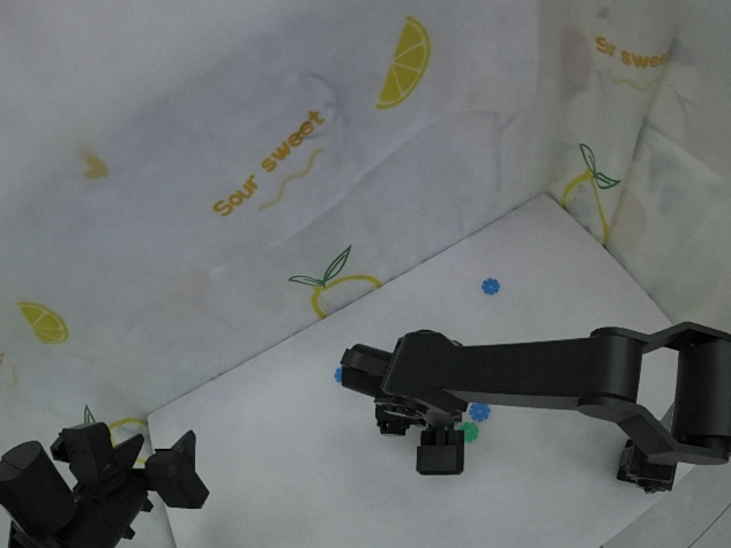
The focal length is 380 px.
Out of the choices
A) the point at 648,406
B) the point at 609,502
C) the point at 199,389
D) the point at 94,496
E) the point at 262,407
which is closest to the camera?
the point at 94,496

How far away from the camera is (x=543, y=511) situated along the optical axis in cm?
43.0

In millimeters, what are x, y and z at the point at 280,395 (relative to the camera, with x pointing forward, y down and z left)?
(658, 223, 157)

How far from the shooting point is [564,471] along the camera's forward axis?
0.452 metres

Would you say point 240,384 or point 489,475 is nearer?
point 489,475

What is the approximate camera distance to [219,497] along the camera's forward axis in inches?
22.65

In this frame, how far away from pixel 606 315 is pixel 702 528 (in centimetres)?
109.4

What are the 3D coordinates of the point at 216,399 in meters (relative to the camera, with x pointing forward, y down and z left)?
(0.689, 0.253, 0.299)

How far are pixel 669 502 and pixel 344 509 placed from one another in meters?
1.160

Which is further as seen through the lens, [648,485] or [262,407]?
[262,407]

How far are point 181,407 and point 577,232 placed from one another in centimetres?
88.2

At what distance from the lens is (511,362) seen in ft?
0.797

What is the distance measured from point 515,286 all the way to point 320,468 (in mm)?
460

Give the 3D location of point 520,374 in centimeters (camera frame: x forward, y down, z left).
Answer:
(23.1, 6.7, -10.3)

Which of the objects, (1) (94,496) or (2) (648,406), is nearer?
(1) (94,496)

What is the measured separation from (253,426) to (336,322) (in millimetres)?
253

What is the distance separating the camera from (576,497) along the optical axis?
424 millimetres

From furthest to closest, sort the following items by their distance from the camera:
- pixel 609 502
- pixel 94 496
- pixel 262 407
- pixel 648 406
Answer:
pixel 262 407 > pixel 648 406 > pixel 609 502 > pixel 94 496

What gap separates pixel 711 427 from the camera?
0.451 feet

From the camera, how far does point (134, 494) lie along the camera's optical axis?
27.6 centimetres

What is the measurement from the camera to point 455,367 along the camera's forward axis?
0.286 metres

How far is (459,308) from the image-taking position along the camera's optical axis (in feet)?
2.122

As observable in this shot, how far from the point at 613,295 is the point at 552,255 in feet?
0.456
